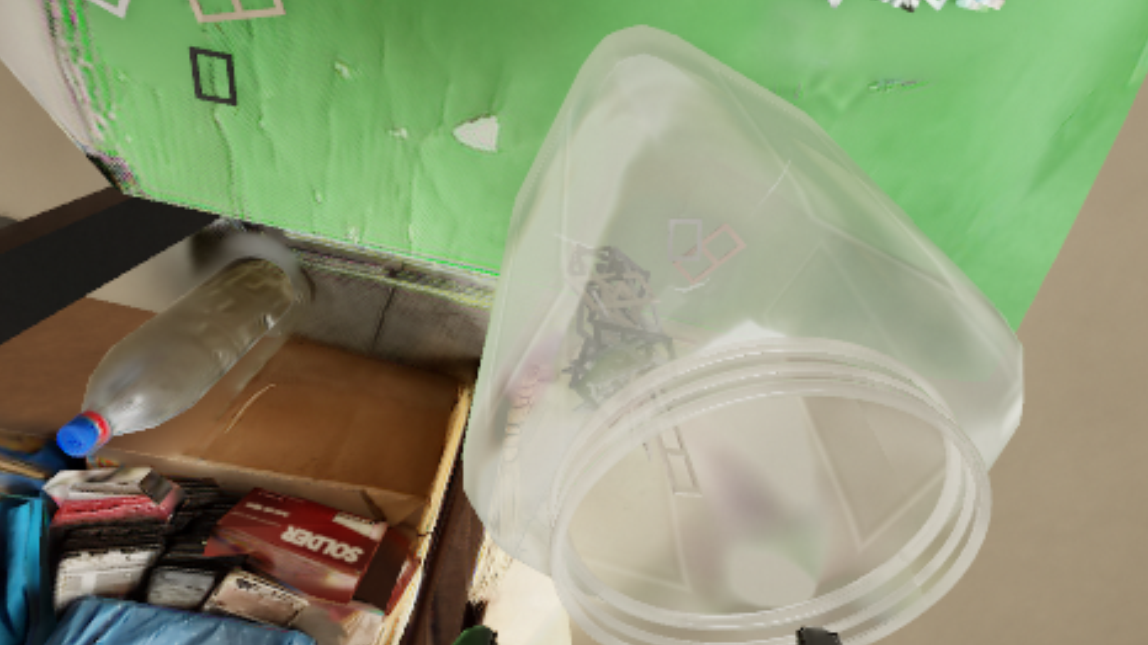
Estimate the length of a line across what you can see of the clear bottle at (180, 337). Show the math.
Physical size ~ 9.0 cm
Endpoints: (160, 310), (214, 384)
Apparent size = sqrt((214 - 160)**2 + (384 - 310)**2) = 92 px
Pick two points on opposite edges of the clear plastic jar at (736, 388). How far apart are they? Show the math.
Physical size ~ 12.4 cm
Endpoints: (500, 270), (990, 515)
Apparent size = sqrt((990 - 500)**2 + (515 - 270)**2) = 548 px
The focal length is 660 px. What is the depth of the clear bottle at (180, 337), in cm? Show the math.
Depth = focal length * physical size / apparent size = 660 * 9.0 / 92 = 64.6 cm
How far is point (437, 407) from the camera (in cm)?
78.8
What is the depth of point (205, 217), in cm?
54.3
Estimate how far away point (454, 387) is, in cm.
83.3
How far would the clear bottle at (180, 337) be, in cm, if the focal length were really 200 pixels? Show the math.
Depth = focal length * physical size / apparent size = 200 * 9.0 / 92 = 19.6 cm
